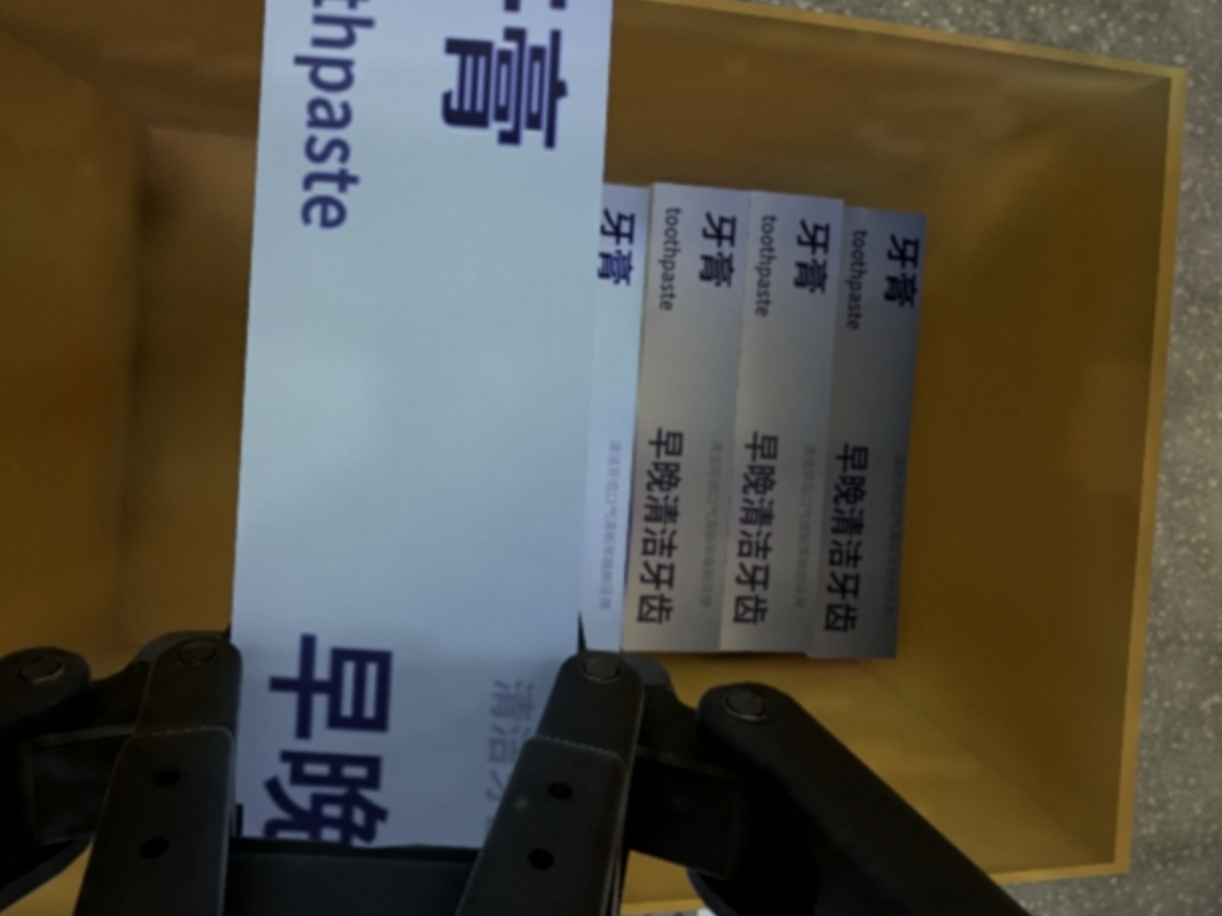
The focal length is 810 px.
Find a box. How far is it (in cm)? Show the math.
Location: (679, 319)
Edge pixels: (672, 649), (697, 187)
Span in the image = √((697 − 672)² + (649 − 187)²) = 463 px
True span ≈ 22.7 cm
Distance = focal length × true span ÷ span in the image = 810 × 22.7 ÷ 463 = 39.7 cm
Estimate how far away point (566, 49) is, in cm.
11.5
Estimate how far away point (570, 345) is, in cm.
11.5
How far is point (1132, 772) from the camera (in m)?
0.282
